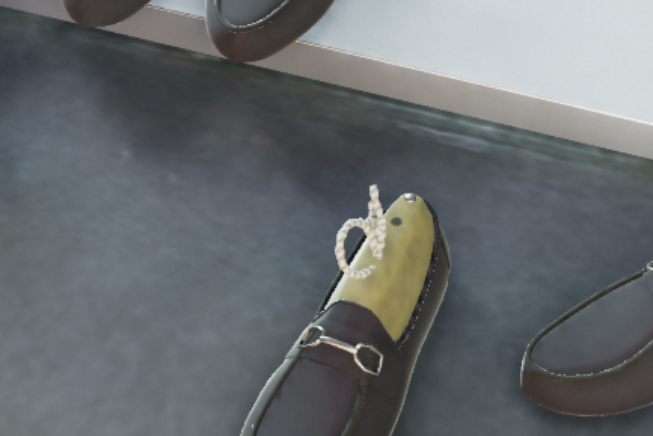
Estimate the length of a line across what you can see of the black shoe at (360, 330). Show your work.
Actual size ≈ 7.1 cm
Endpoints: (318, 310), (417, 358)
Apparent size = sqrt((417 - 318)^2 + (358 - 310)^2) = 110 px
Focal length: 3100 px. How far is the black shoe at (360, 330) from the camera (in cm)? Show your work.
Distance from the camera = focal length * actual size / apparent size = 3100 * 7.1 / 110 = 200.1 cm
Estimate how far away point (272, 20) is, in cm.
209.8
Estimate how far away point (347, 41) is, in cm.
213.4
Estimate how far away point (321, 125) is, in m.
2.133
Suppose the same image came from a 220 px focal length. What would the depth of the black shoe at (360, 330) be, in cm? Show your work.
Distance from the camera = focal length * actual size / apparent size = 220 * 7.1 / 110 = 14.2 cm
